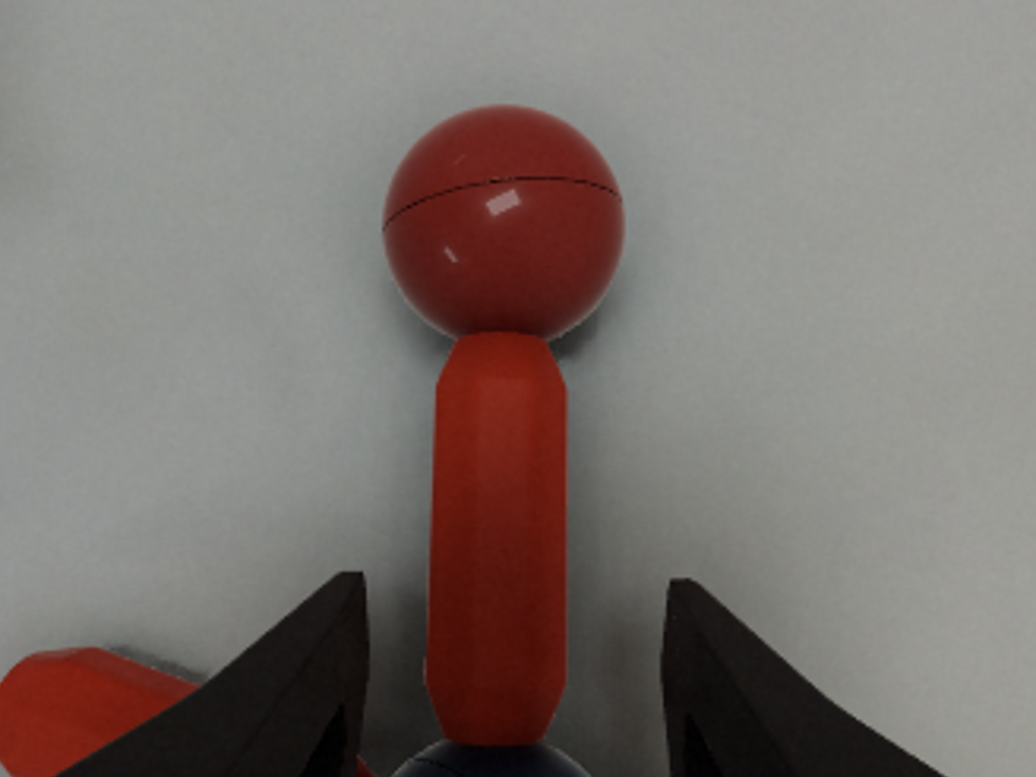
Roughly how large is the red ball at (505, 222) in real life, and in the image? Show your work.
Actual size ≈ 3.3 cm
Endpoints: (382, 222), (625, 222)
Size in pixels = 625 − 382 = 243 px
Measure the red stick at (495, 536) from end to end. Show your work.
Actual size ≈ 5.0 cm
Endpoints: (495, 332), (495, 744)
Size in pixels = 744 − 332 = 412 px
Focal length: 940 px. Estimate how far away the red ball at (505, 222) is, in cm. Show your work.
Distance = focal length × actual size / size in pixels = 940 × 3.3 / 243 = 12.8 cm
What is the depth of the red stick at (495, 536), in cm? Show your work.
Distance = focal length × actual size / size in pixels = 940 × 5.0 / 412 = 11.4 cm
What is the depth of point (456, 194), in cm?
11.9
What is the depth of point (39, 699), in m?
0.119
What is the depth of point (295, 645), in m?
0.084
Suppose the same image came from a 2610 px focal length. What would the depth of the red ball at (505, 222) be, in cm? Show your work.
Distance = focal length × actual size / size in pixels = 2610 × 3.3 / 243 = 35.4 cm
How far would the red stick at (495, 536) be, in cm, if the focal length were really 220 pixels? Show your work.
Distance = focal length × actual size / size in pixels = 220 × 5.0 / 412 = 2.7 cm
